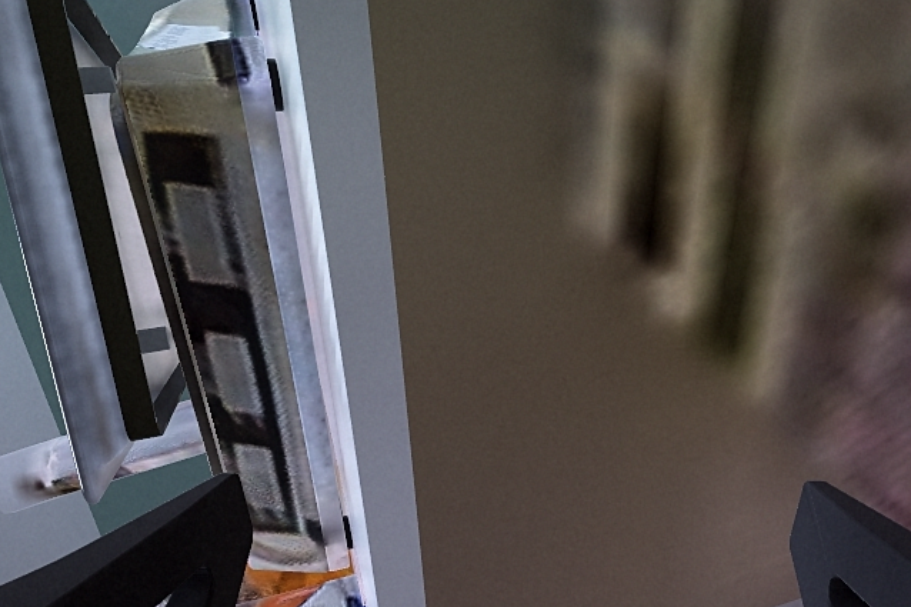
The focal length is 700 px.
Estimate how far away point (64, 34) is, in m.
0.28
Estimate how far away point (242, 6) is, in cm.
54.2
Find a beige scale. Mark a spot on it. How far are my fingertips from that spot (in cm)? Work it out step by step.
Where the fingertips would meet: pixel (518, 506), depth ≈ 11.5 cm
Beige scale: pixel (244, 320), depth ≈ 39.7 cm
Ahead = object depth - fingertip depth = 39.7 - 11.5 = 28.2 cm
Right of the fingertips ≈ -15.2 cm
Down from the fingertips ≈ -4.3 cm
Straight-line distance = √(ahead² + right² + down²) = √(28.2² + (-15.2)² + (-4.3)²) = 32.3 cm
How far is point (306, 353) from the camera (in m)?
0.41
